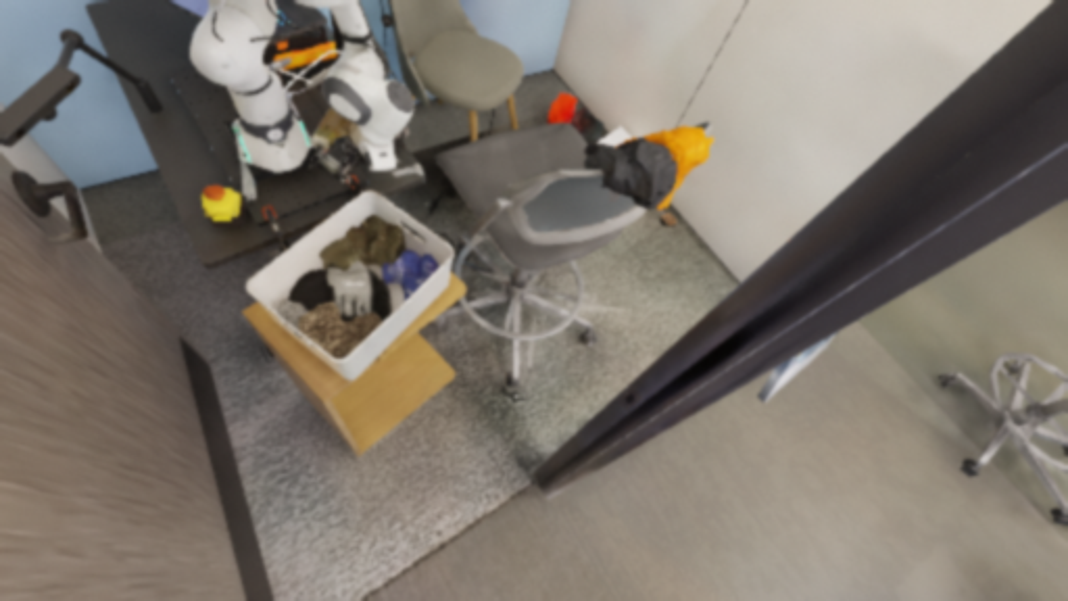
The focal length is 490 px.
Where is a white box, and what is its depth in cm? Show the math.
Location: (278, 282)
Edge pixels: (294, 337), (412, 219)
Apparent size = √((412 − 294)² + (337 − 219)²) = 167 px
Physical size ≈ 39.8 cm
Distance from the camera = focal length × physical size / apparent size = 490 × 39.8 / 167 = 116.8 cm
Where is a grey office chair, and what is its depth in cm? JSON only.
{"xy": [524, 224], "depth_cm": 119.5}
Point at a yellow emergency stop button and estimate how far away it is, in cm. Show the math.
Location: (217, 199)
Edge pixels: (224, 187), (224, 227)
Apparent size = 227 − 187 = 40 px
Physical size ≈ 10.1 cm
Distance from the camera = focal length × physical size / apparent size = 490 × 10.1 / 40 = 123.7 cm
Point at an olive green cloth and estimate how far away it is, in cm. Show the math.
Location: (380, 243)
Edge pixels: (325, 246), (404, 237)
Apparent size = √((404 − 325)² + (246 − 237)²) = 80 px
Physical size ≈ 19.4 cm
Distance from the camera = focal length × physical size / apparent size = 490 × 19.4 / 80 = 118.8 cm
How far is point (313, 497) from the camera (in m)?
1.621
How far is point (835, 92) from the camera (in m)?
1.735
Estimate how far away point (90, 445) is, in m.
0.824
